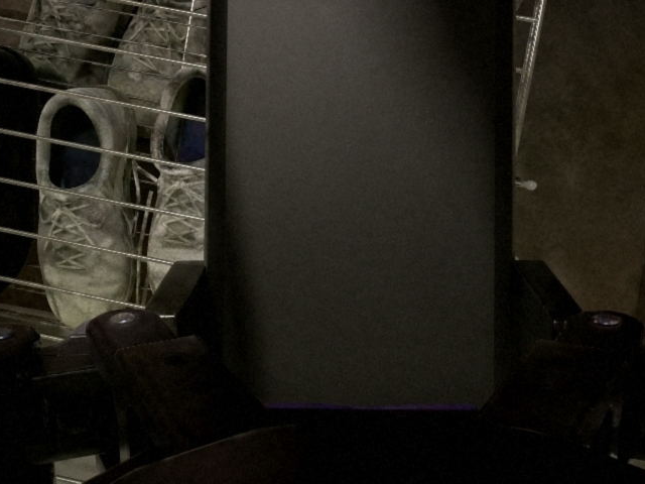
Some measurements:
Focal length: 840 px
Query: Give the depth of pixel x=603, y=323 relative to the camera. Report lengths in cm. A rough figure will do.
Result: It's 13 cm away.
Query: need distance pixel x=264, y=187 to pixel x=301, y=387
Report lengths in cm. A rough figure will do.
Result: My estimate is 4 cm.
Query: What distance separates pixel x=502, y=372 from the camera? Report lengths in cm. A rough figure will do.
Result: Roughly 17 cm.
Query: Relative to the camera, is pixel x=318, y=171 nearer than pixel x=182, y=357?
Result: no
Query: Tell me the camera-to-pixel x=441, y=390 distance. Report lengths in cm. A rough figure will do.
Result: Depth: 17 cm.
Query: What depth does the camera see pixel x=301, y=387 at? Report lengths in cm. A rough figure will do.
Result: Roughly 17 cm.
